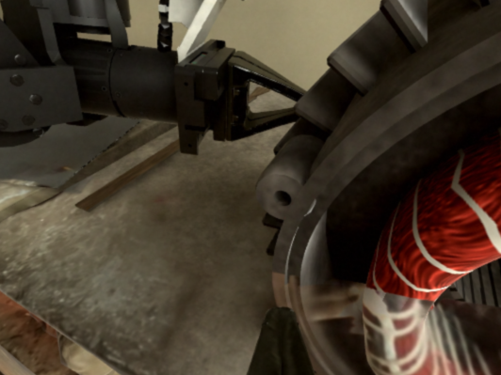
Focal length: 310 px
Determine the left-right offset of the long flat brown strip at (146,167) from the fingertips. Measure in millimeters.
Answer:
left 177
In order to align with the spot at pixel (55,26), should the arm translate left or right?
Answer:
left
Required end-effector translation to the spot at pixel (344,62) in millimeters?
Answer:
right 19; up 71; forward 36
Where does the spot at pixel (476,140) sit relative to the end effector, in its frame, along all three axes in millimeters?
Answer:
right 66; up 47; forward 34
Along the viewing direction, how far away is the long flat brown strip at (146,167) in millimeters? Digits only.
Answer:
404
